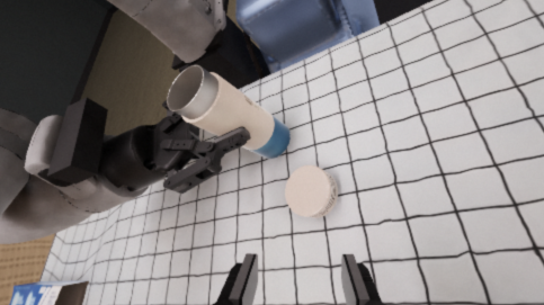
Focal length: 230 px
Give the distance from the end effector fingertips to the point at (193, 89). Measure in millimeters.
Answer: 225 millimeters.
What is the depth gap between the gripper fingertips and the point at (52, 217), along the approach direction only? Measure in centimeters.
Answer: 12.6 centimeters.
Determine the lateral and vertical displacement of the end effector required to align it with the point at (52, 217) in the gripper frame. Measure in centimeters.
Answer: Left 29.4 centimeters and down 3.0 centimeters.
